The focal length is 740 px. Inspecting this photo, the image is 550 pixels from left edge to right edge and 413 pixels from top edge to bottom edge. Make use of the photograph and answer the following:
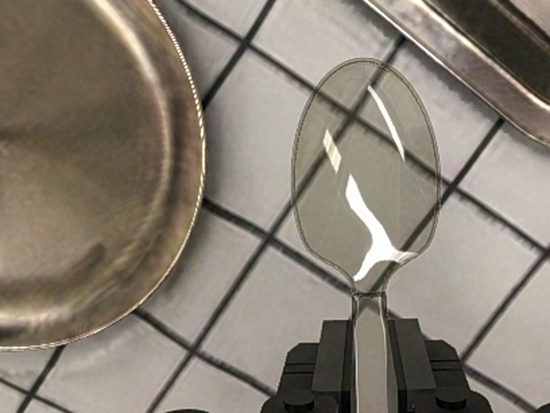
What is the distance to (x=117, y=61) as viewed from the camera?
0.737 feet

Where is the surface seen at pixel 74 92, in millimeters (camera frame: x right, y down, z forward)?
(-59, -34, 229)

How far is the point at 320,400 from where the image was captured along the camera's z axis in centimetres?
11.9

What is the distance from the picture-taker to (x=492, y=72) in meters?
0.20

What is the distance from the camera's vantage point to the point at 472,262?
0.757ft

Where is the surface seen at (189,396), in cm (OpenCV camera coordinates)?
(-2.9, 6.5, 25.9)

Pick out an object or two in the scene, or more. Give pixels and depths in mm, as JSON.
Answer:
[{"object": "silver metal plate", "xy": [55, 162], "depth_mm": 237}]

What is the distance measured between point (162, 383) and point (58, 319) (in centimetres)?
4.1

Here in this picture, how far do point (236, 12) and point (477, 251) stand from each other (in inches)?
4.08

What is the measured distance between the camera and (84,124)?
0.23 m

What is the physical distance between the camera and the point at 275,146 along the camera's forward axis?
0.748ft

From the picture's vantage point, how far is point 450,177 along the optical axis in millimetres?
223

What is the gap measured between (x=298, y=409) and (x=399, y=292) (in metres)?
0.13

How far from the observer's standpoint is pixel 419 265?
0.767ft

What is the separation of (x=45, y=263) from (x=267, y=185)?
77 mm
